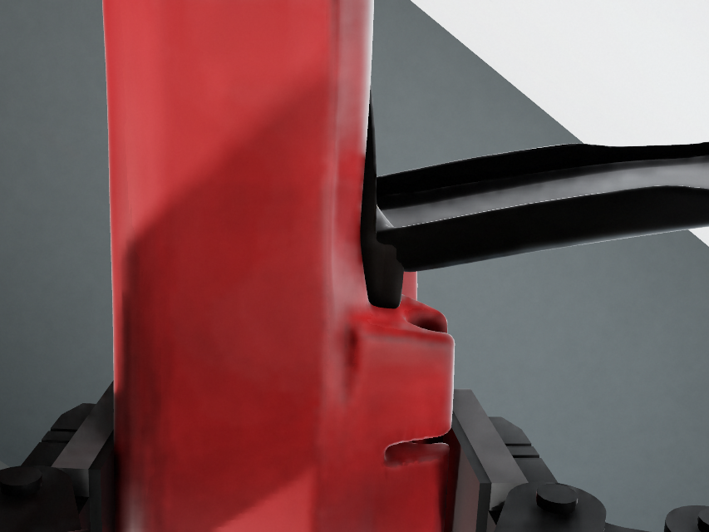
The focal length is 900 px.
> i need the depth for the point at [169, 285]
(Unit: centimetres)
11.6 centimetres, roughly.
> i need the depth for the point at [656, 209]
(Unit: centimetres)
12.8 centimetres, roughly.
> i need the depth for the point at [701, 112]
(Unit: centimetres)
37.5 centimetres, roughly.
> i need the depth for the point at [194, 119]
(Unit: centimetres)
11.1 centimetres, roughly.
> i need the depth for the point at [274, 28]
(Unit: centimetres)
10.8 centimetres, roughly.
